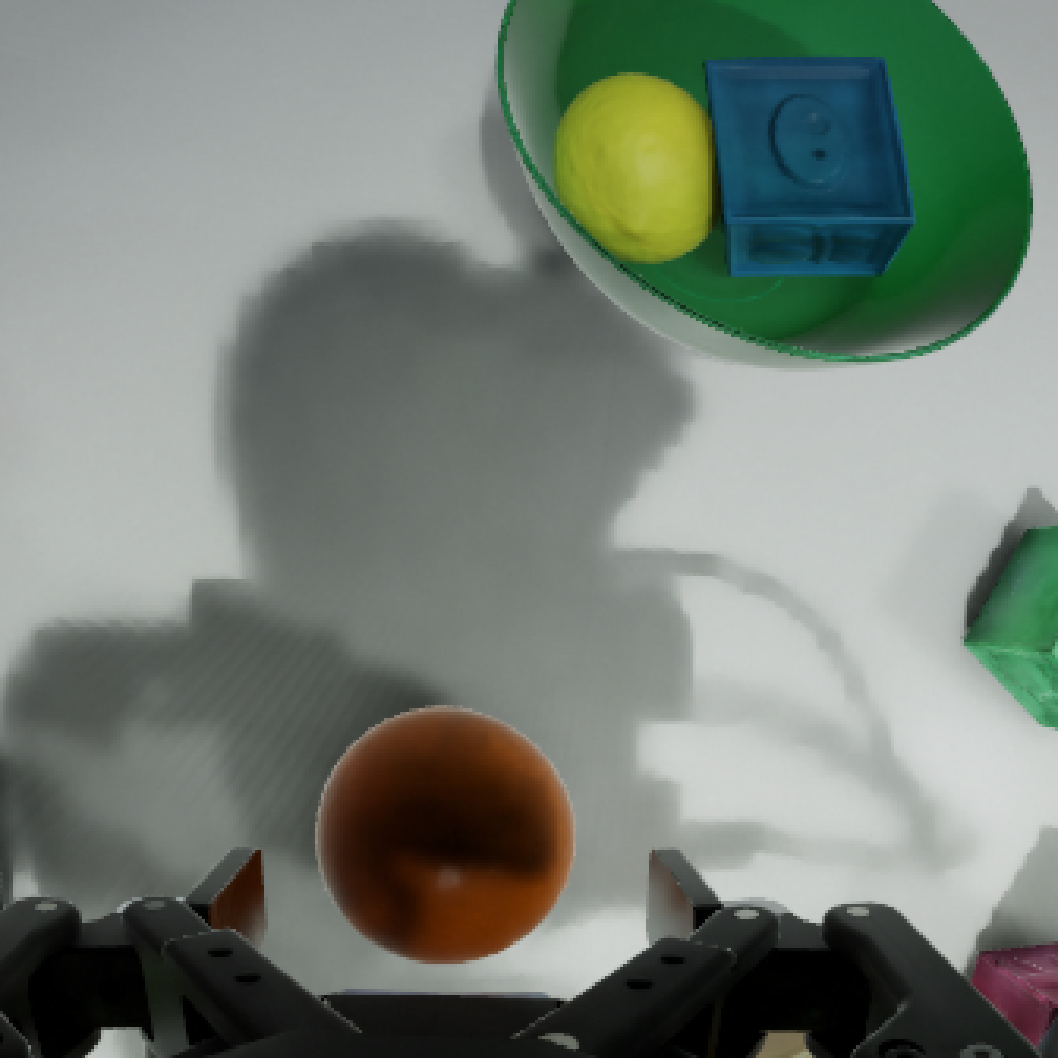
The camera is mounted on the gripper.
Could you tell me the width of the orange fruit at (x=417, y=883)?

6.7cm

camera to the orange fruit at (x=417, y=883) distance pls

18.0cm

